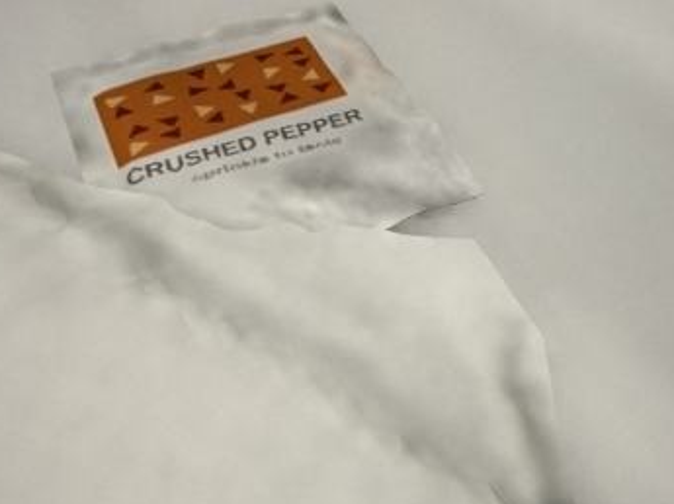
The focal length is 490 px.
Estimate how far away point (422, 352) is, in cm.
6.2
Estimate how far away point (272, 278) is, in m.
0.07
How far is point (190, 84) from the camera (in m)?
0.09
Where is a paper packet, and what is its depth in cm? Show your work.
Location: (305, 90)
Edges: (84, 182), (412, 100)
Size in pixels = √((412 - 84)² + (182 - 100)²) = 338 px
Real size ≈ 6.0 cm
Depth = focal length × real size / size in pixels = 490 × 6.0 / 338 = 8.7 cm
